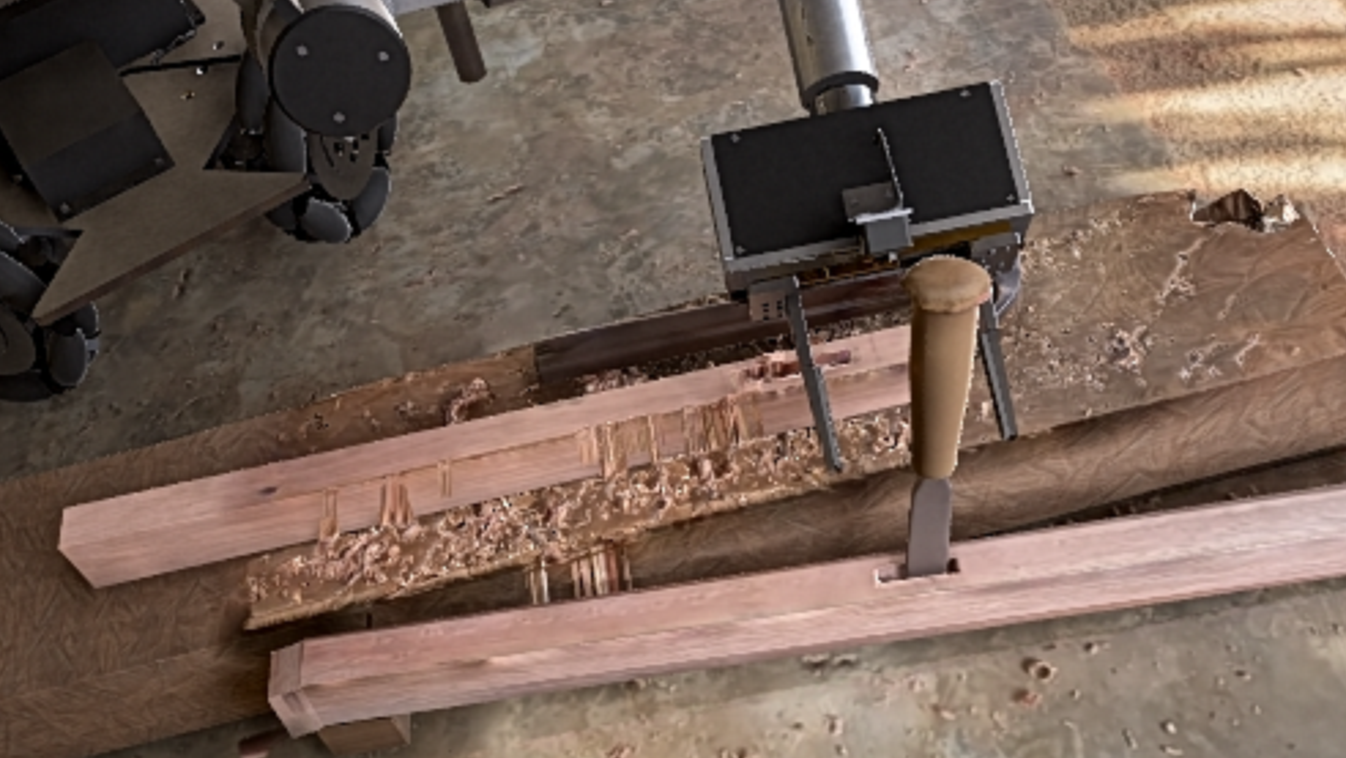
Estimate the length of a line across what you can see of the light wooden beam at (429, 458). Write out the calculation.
True span: about 4.9 cm
Edge pixels: (424, 430), (441, 511)
Apparent span = sqrt((441 - 424)^2 + (511 - 430)^2) = 83 px
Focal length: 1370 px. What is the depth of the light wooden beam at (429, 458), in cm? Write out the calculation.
Distance = focal length * true span / apparent span = 1370 * 4.9 / 83 = 80.9 cm
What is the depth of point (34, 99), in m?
0.923
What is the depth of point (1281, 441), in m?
0.842
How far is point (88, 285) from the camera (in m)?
0.866
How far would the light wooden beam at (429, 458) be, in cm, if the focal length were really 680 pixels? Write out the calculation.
Distance = focal length * true span / apparent span = 680 * 4.9 / 83 = 40.1 cm
